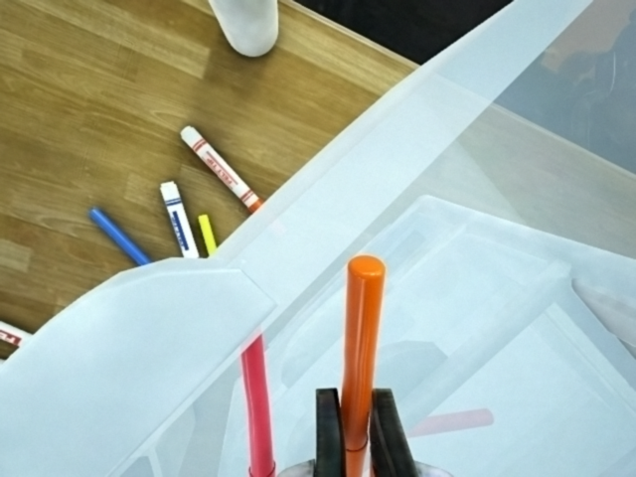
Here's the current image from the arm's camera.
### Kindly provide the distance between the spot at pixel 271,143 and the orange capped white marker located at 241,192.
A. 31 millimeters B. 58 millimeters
B

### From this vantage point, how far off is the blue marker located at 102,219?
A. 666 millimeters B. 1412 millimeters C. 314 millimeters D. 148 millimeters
C

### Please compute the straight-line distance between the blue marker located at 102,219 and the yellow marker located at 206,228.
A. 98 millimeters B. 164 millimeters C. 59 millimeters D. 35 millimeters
A

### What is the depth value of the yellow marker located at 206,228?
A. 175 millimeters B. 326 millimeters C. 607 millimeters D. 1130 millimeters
B

